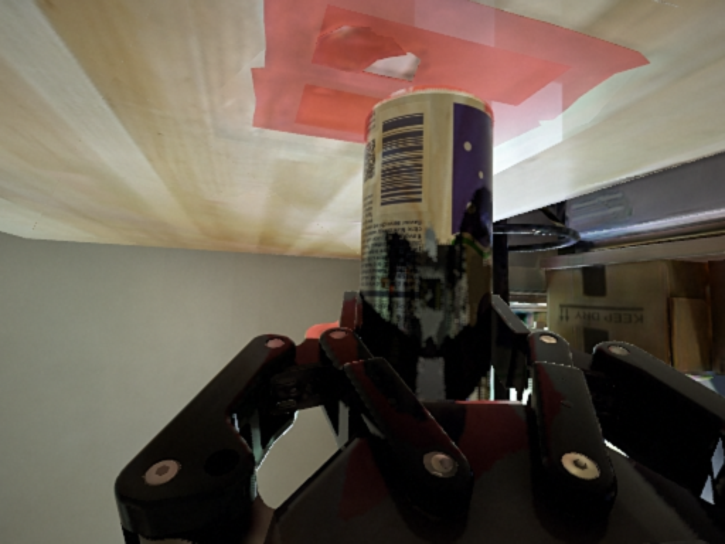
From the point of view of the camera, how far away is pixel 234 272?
928mm

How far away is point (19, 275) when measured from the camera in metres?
0.80

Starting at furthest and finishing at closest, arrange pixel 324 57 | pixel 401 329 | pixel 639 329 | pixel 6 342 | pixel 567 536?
pixel 639 329
pixel 6 342
pixel 324 57
pixel 401 329
pixel 567 536

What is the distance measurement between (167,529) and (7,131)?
0.32 meters

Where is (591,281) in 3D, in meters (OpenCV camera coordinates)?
(0.620, 0.025, 1.039)

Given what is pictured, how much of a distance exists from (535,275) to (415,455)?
124.2 centimetres

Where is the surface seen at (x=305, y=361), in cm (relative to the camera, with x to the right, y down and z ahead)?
(-1.7, 2.7, 11.3)

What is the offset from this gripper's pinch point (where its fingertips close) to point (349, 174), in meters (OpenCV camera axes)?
(-0.037, -0.101, 0.164)

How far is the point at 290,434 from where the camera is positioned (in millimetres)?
946

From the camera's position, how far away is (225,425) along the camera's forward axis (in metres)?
0.08

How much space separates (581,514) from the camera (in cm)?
6.4

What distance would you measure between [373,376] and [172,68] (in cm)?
18.0

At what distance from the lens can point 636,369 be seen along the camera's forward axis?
105mm

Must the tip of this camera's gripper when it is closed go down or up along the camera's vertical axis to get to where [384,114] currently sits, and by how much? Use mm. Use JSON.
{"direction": "up", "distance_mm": 76}

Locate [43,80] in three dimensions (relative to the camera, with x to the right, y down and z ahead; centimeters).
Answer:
(-16.5, -9.9, 19.8)

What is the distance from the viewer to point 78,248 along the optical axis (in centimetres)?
83.2

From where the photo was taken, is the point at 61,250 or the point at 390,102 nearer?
the point at 390,102

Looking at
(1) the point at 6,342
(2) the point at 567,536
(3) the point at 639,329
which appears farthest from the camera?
(3) the point at 639,329

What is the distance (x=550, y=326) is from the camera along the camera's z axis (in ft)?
3.83

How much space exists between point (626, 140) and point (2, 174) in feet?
1.72

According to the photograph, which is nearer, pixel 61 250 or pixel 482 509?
pixel 482 509

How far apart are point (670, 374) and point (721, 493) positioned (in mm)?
33

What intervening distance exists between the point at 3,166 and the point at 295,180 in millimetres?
255

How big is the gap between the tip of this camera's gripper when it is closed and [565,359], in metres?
0.07

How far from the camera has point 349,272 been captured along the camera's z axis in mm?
1017

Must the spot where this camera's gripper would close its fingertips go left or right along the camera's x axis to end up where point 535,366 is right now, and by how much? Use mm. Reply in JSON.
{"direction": "right", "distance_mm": 20}

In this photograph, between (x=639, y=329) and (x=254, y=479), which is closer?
(x=254, y=479)
